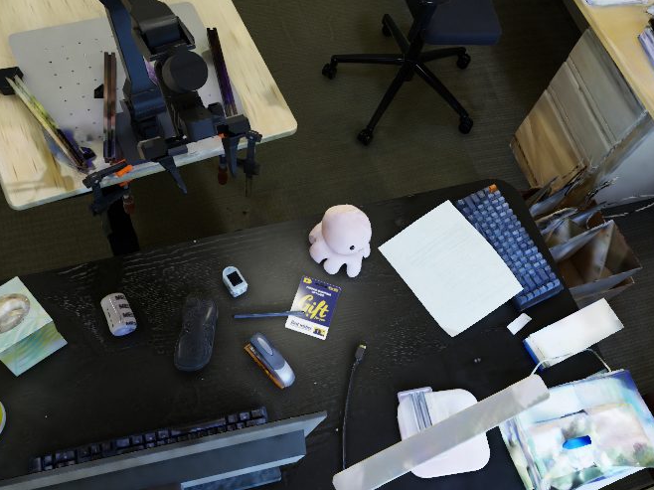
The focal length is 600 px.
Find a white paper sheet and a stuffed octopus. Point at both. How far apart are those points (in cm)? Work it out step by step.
White paper sheet: at (461, 279), depth ≈ 142.3 cm
Stuffed octopus: at (352, 242), depth ≈ 131.8 cm
Offset across the image ≈ 27.2 cm
Depth offset = 142.3 - 131.8 = 10.5 cm
Distance = sqrt(offset across the image^2 + depth offset^2) = sqrt(27.2^2 + 10.5^2) = 29.2 cm
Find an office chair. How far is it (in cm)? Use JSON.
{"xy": [457, 10], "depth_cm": 211.5}
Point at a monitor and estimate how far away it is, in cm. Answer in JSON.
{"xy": [216, 456], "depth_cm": 91.8}
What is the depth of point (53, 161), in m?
1.347
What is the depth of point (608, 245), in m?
2.192
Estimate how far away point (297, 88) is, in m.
2.523
